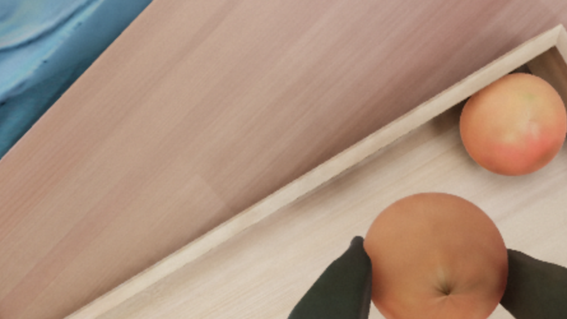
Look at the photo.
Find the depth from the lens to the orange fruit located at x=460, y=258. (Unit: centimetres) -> 10.8
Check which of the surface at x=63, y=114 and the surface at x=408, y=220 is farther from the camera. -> surface at x=63, y=114
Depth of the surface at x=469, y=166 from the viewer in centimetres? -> 20.5
